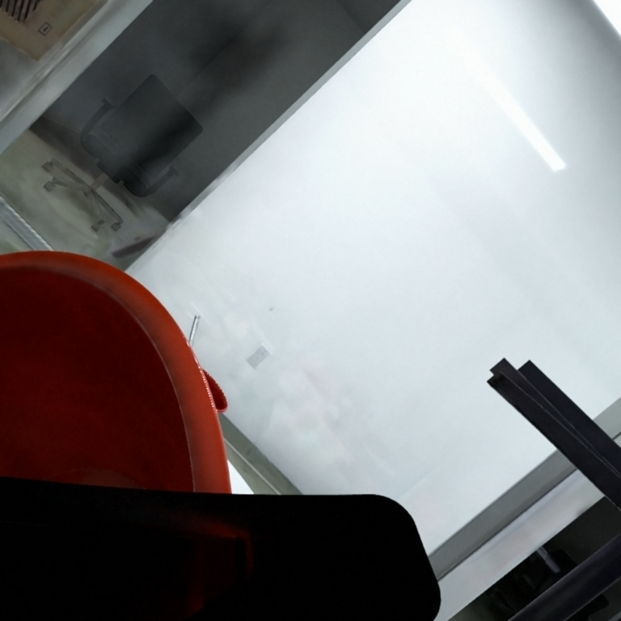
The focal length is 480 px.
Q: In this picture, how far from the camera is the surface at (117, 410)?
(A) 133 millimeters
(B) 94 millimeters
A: (A)
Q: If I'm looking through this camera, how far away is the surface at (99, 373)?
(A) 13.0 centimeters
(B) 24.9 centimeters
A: (A)
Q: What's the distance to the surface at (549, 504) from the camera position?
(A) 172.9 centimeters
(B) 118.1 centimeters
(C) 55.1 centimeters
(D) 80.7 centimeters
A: (D)
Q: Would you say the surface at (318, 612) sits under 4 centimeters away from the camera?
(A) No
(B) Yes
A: (B)
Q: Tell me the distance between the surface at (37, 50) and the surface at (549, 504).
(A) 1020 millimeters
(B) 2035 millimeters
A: (A)
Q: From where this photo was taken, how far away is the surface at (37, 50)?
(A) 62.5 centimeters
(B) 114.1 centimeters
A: (A)
